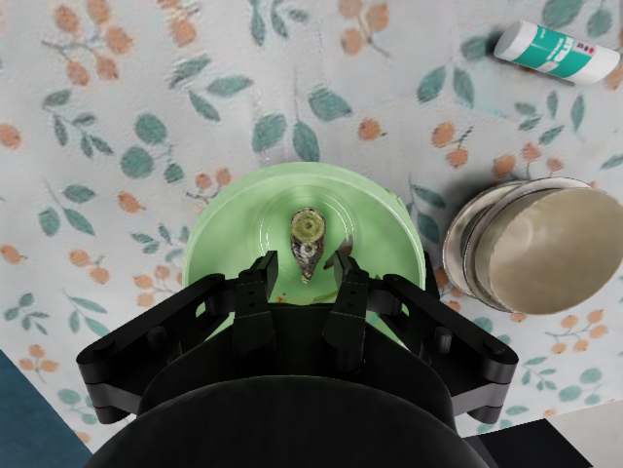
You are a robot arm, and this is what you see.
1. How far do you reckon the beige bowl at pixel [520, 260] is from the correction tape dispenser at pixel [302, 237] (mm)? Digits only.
245
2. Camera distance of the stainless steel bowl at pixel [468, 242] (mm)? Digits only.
183
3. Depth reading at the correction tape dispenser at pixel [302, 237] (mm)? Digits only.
214
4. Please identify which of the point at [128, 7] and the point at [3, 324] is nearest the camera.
point at [128, 7]
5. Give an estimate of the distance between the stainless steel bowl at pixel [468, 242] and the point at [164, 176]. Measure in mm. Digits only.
308
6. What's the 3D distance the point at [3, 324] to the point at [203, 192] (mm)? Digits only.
322
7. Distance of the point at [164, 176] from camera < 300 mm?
Yep
